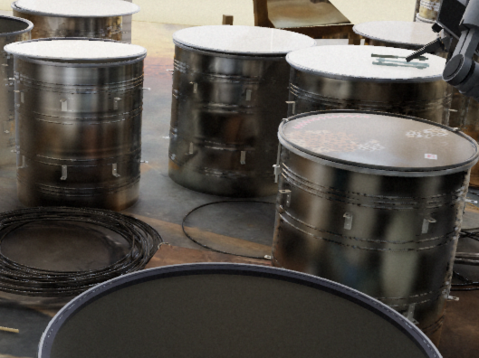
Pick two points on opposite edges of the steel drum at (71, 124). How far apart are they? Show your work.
Actual span ≈ 37.2 cm
Edges: (15, 124), (141, 124)
Apparent span = 141 − 15 = 126 px
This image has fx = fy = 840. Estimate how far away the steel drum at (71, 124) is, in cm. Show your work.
Depth = focal length × actual span ÷ apparent span = 840 × 37.2 ÷ 126 = 248.0 cm
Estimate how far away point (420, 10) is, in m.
3.39
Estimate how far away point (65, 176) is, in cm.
244.5
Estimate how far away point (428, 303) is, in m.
1.75
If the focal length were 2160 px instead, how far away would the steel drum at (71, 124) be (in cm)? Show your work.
Depth = focal length × actual span ÷ apparent span = 2160 × 37.2 ÷ 126 = 637.7 cm
